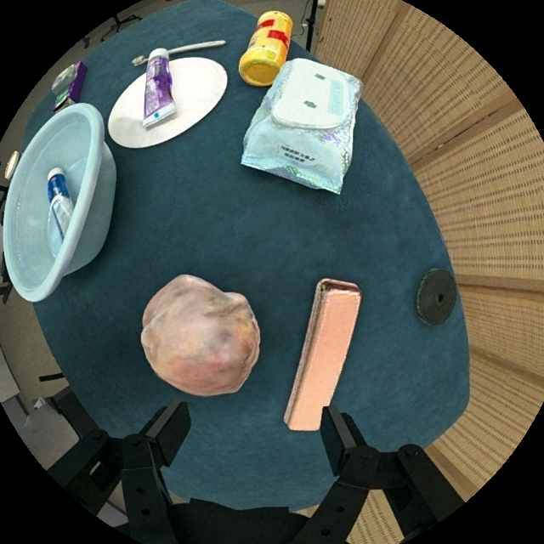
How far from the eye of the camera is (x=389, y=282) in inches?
9.22

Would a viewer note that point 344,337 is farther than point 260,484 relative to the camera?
No

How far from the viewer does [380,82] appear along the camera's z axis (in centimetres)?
54.4

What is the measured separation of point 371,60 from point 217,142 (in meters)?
0.959

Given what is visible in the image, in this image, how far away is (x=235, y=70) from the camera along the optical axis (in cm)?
21.1

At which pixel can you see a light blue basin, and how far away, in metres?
(46, 266), 0.182 metres

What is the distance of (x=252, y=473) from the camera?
24.2 centimetres

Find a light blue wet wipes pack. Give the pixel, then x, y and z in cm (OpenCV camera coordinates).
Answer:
(287, 118), at (1.4, -13.6, 14.9)

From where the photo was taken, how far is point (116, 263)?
0.219 m

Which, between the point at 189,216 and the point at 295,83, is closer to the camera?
the point at 295,83

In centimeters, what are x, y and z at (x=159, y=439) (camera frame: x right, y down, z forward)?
(-4.9, 7.3, 6.0)

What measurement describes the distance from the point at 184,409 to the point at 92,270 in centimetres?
25.4

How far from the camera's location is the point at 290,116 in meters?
0.149

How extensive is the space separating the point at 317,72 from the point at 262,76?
86mm

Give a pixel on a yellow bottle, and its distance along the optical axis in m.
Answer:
(254,60), 0.160 m

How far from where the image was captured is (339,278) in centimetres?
23.1

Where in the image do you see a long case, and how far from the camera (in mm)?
(324,347), 208 mm

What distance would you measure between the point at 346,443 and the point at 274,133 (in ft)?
0.744

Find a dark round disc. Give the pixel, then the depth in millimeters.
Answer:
(438, 305), 222 millimeters

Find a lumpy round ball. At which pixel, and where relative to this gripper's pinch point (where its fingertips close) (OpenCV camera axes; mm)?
(184, 327), offset (-59, -39, 51)

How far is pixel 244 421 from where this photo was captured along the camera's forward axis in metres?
0.235

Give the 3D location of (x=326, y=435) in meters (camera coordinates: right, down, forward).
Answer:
(0.028, 0.084, 0.081)
